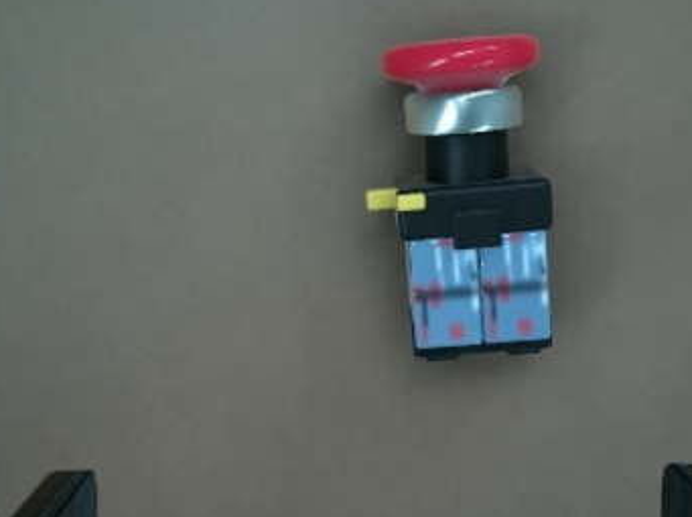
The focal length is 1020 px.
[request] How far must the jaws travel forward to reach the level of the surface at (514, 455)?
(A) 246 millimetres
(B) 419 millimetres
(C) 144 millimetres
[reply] C
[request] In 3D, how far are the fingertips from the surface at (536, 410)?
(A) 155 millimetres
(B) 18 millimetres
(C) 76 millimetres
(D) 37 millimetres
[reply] A
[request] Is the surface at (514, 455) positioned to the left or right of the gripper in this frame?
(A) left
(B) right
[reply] B
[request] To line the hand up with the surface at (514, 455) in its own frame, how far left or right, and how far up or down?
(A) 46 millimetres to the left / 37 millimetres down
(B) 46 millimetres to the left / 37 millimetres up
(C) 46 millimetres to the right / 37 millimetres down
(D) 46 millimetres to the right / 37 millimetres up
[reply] C
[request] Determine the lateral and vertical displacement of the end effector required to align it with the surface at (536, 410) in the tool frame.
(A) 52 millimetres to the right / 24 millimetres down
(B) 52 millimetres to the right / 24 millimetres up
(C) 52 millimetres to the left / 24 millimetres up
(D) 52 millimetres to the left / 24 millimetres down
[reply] A
